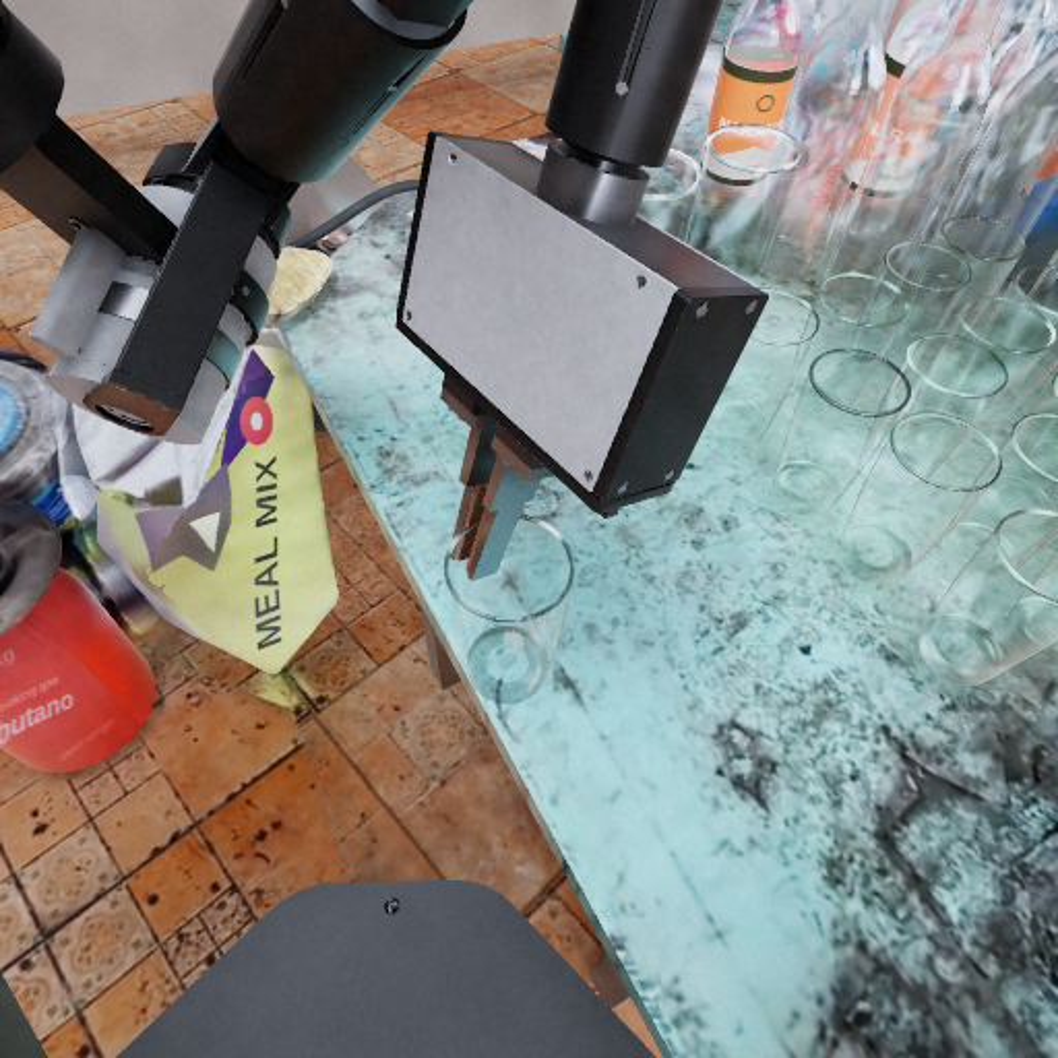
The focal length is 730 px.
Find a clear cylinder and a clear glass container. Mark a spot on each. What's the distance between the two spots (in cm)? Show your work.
Clear cylinder: pixel (1019, 602), depth: about 37.0 cm
Clear glass container: pixel (829, 457), depth: about 46.6 cm
Gap in the image plane: about 10.0 cm
Depth gap = 46.6 - 37.0 = 9.6 cm
Straight-line distance = sqrt(gap in the image plane^2 + depth gap^2) = sqrt(10.0^2 + 9.6^2) = 13.9 cm
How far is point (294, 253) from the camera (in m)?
0.660
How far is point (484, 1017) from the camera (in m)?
0.569
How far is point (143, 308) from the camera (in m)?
0.343
